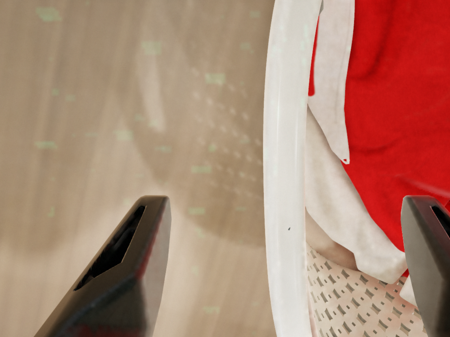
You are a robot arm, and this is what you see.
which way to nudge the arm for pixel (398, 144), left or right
Looks like right.
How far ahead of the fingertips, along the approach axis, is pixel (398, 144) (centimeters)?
Estimated 11.3 centimeters.
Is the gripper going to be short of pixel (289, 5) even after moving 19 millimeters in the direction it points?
yes
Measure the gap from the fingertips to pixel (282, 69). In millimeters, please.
40 millimeters.
